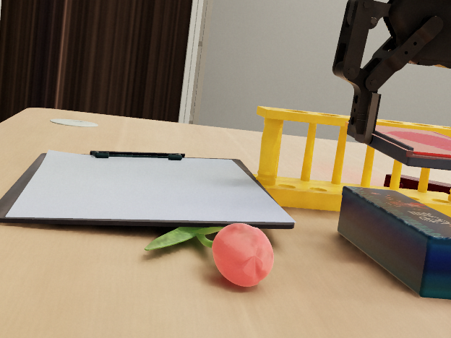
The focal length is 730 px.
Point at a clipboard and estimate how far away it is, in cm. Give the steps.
Location: (59, 193)
Edges: (12, 185), (267, 191)
Span in pixels = √((267 − 12)² + (191 − 185)²) = 255 px
Actual span ≈ 22.0 cm
Depth = focal length × actual span ÷ span in pixels = 730 × 22.0 ÷ 255 = 63.0 cm
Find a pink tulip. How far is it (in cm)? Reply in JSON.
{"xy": [242, 252], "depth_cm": 41.8}
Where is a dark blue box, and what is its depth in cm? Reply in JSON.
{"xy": [380, 218], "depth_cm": 52.2}
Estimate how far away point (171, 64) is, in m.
2.120
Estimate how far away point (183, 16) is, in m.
2.104
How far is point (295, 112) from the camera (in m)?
0.682
